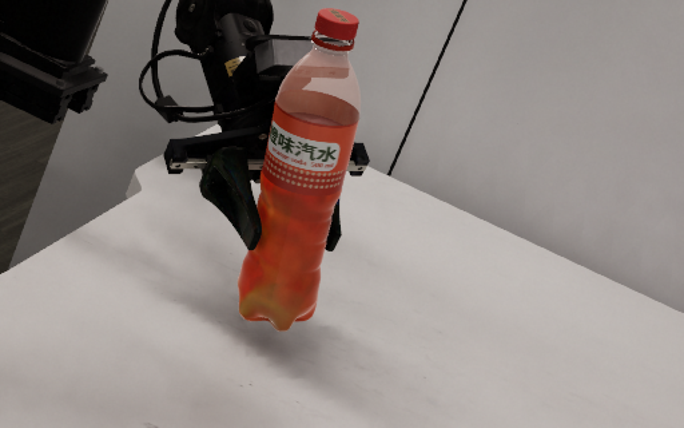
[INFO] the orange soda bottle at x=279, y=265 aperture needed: 6.1 centimetres
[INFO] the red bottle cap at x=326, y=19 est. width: 3.0 centimetres
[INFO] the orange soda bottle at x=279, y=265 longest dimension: 22.4 centimetres
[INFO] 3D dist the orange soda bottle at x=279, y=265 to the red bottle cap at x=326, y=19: 19.0 centimetres
